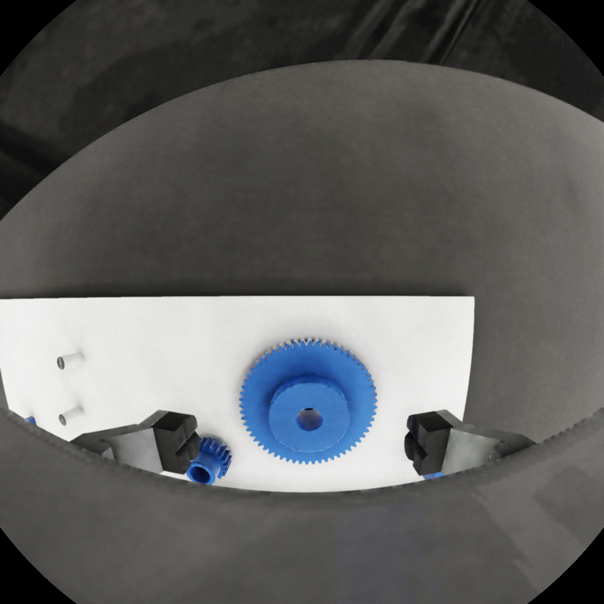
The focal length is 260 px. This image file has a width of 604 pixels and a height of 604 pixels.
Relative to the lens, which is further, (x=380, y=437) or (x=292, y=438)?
(x=380, y=437)

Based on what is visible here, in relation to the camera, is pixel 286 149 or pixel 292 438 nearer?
pixel 292 438

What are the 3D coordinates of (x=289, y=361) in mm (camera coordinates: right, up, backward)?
(-5, -25, -108)

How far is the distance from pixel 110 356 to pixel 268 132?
156 millimetres

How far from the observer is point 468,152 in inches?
4.86

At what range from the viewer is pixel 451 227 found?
0.12 meters

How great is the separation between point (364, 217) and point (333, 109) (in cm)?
7.2

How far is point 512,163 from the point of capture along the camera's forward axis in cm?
12.3

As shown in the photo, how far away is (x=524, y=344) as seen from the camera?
125 millimetres

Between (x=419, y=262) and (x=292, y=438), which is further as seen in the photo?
(x=419, y=262)

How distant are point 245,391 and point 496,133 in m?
0.23

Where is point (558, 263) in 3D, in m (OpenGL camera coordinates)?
(0.190, 0.028, -0.124)

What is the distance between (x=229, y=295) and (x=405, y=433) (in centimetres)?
11.7

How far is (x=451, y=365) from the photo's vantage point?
0.386 ft

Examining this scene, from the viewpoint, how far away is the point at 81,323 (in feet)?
0.39

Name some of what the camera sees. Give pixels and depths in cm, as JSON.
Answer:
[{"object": "large blue gear", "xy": [283, 390], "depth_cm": 9.7}]

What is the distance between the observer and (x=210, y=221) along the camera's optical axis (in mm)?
125

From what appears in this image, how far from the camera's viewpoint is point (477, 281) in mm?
125
